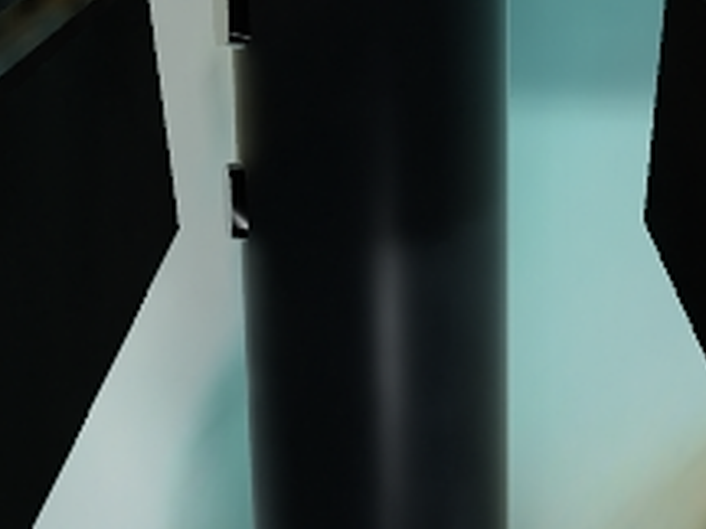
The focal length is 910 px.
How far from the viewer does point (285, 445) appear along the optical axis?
0.111 m

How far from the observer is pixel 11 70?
64mm

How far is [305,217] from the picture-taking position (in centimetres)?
10.2

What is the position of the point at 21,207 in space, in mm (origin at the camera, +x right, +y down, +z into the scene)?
(-22, -4, 63)

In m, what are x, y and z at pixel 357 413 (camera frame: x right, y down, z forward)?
(0.001, 0.016, 0.106)

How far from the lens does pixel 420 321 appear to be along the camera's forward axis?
0.340ft

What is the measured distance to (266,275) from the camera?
108 mm

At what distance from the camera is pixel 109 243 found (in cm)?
8.0

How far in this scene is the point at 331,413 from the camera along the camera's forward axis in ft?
0.350

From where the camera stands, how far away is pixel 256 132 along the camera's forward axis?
10.4 centimetres

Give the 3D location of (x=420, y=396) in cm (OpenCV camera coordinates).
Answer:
(0.8, 1.4, 10.6)

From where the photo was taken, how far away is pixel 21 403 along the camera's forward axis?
0.064 m
